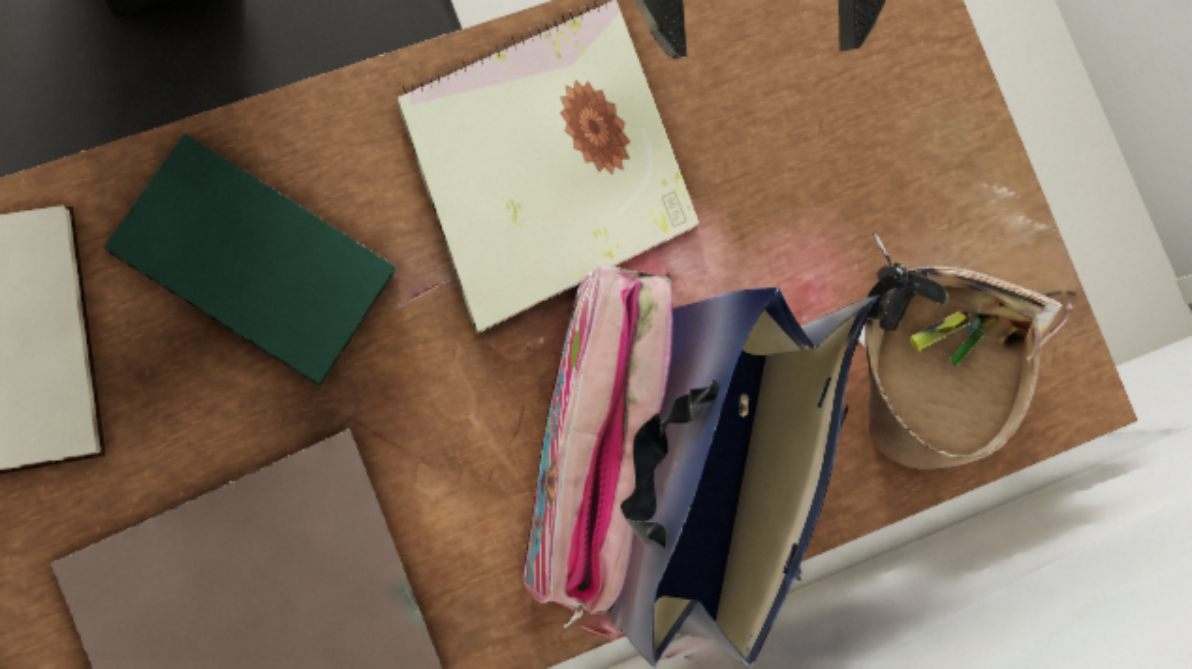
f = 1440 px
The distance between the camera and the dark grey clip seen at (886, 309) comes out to 1.034 meters.
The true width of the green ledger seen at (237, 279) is 0.107 meters.
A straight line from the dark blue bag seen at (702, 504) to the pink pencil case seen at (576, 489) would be 0.161 meters long.
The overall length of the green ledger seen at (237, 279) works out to 0.197 meters.
